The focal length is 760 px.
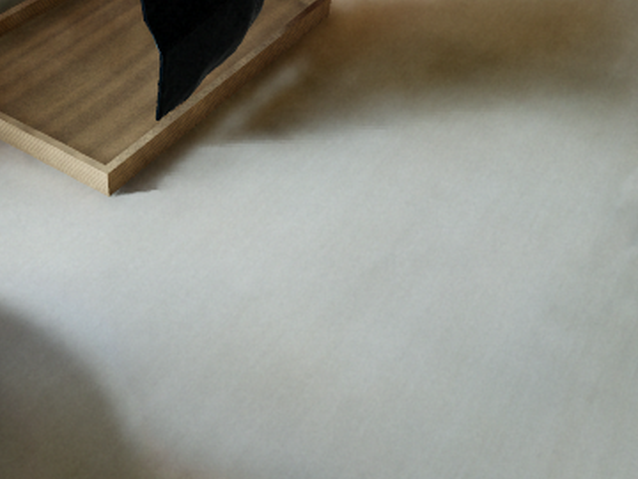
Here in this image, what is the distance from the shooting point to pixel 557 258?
0.66 m

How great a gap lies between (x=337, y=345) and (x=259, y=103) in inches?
11.82

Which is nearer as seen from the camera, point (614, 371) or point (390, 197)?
point (614, 371)

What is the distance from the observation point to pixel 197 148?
0.70m

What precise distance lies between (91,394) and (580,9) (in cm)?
78.5

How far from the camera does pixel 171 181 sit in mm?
664

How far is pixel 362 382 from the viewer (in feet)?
1.78

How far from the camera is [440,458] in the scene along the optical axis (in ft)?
1.66

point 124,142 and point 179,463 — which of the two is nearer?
point 179,463

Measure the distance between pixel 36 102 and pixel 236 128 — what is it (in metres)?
0.19

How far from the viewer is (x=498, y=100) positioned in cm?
82.2

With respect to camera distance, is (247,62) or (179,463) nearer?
(179,463)

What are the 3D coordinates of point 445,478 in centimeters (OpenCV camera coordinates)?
(8.4, 15.8, 49.7)

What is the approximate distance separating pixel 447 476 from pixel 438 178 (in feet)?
1.00

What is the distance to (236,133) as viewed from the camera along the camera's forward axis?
72.3 cm

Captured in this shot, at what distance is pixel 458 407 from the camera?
0.54m

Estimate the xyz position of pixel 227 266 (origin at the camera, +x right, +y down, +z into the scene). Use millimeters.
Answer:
(-73, 22, 602)
